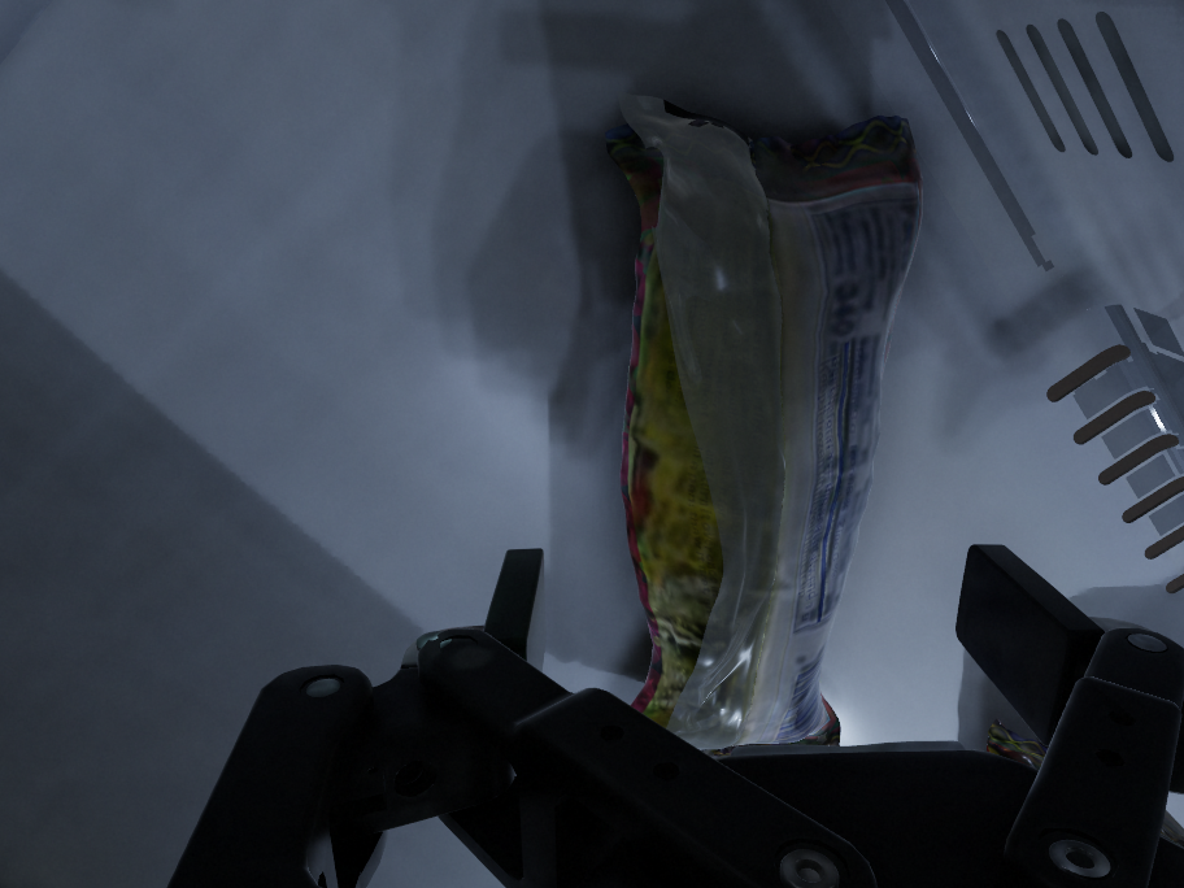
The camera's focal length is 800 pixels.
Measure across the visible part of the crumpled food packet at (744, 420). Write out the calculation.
Actual size ≈ 5.7 cm
Endpoints: (623, 426), (880, 415)
Apparent size = sqrt((880 - 623)^2 + (426 - 415)^2) = 257 px
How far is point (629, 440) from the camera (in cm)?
18.8
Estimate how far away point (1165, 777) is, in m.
0.087
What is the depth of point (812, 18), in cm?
17.0
